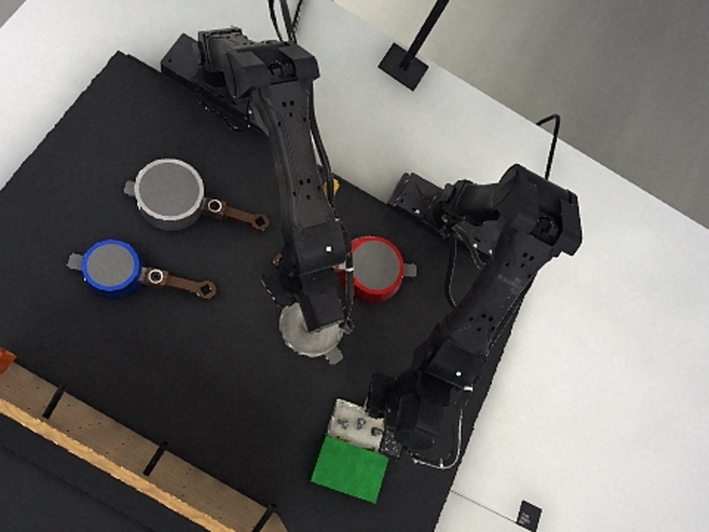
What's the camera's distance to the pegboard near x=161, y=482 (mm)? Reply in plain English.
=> The pegboard near x=161, y=482 is at a depth of 611 millimetres.
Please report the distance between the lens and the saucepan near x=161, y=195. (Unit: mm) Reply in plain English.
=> The distance between the lens and the saucepan near x=161, y=195 is 919 millimetres.
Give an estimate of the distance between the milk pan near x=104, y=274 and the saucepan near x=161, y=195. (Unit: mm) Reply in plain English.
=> From the milk pan near x=104, y=274 to the saucepan near x=161, y=195 it is 166 millimetres.
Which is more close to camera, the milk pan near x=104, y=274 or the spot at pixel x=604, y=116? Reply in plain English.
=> Of the milk pan near x=104, y=274 and the spot at pixel x=604, y=116, the one in front from the camera's view is the milk pan near x=104, y=274.
